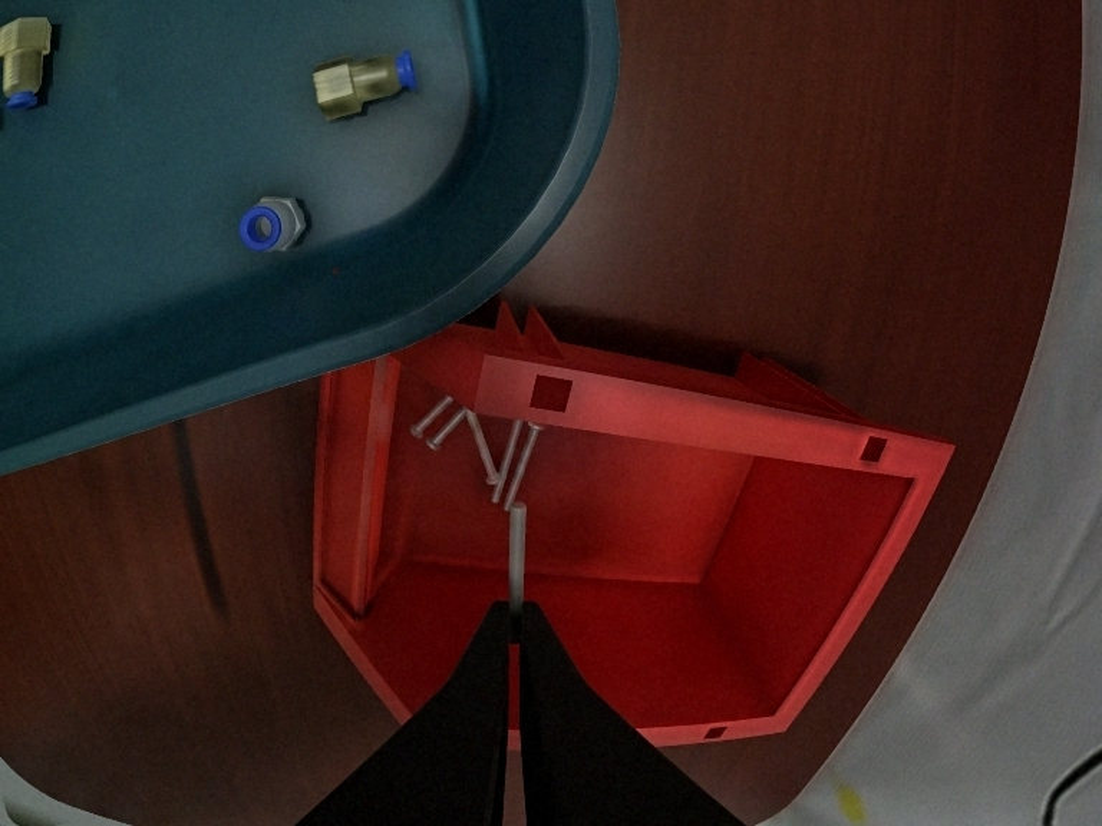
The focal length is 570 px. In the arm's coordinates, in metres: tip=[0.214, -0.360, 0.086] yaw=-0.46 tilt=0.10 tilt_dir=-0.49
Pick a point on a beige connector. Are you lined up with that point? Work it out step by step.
Beige connector: at (26, 82)
Where the gripper would land: (492, 464)
Error right in the picture ~ -0.140 m
Error up in the picture ~ 0.123 m
Picture right, in the arm's axes = (cos(yaw), sin(yaw)) = (cos(-0.46), sin(-0.46)) = (0.896, -0.444)
Picture up, in the arm's axes = (-sin(yaw), cos(yaw)) = (0.444, 0.896)
Move = error right * picture right + error up * picture up = -0.140 * (0.896, -0.444) + 0.123 * (0.444, 0.896) = (-0.071, 0.172) m
Target = tip + move = (0.214, -0.360) + (-0.071, 0.172) = (0.143, -0.188) m
Distance to move = sqrt((-0.071)**2 + 0.172**2) = 0.186 m
Lined up (within 0.02 m)? 0.186 >= 0.02, so no
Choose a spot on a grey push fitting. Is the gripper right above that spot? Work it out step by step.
Grey push fitting: at (271, 217)
Where the gripper would land: (492, 464)
Error right in the picture ~ -0.053 m
Error up in the picture ~ 0.074 m
Picture right, in the arm's axes = (cos(yaw), sin(yaw)) = (cos(-0.46), sin(-0.46)) = (0.896, -0.444)
Picture up, in the arm's axes = (-sin(yaw), cos(yaw)) = (0.444, 0.896)
Move = error right * picture right + error up * picture up = -0.053 * (0.896, -0.444) + 0.074 * (0.444, 0.896) = (-0.015, 0.090) m
Target = tip + move = (0.214, -0.360) + (-0.015, 0.090) = (0.199, -0.270) m
Distance to move = sqrt((-0.015)**2 + 0.090**2) = 0.091 m
Lined up (within 0.02 m)? 0.091 >= 0.02, so no
